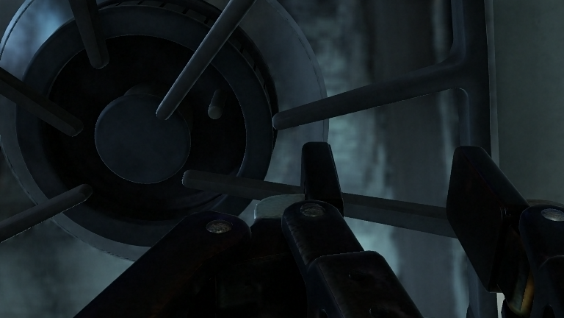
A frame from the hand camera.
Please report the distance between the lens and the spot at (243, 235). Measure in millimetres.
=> 115
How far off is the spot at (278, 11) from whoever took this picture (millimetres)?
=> 298
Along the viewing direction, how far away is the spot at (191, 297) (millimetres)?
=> 102
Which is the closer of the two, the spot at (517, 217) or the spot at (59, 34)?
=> spot at (517, 217)
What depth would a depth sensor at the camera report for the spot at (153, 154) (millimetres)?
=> 280
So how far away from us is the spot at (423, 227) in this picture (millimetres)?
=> 260
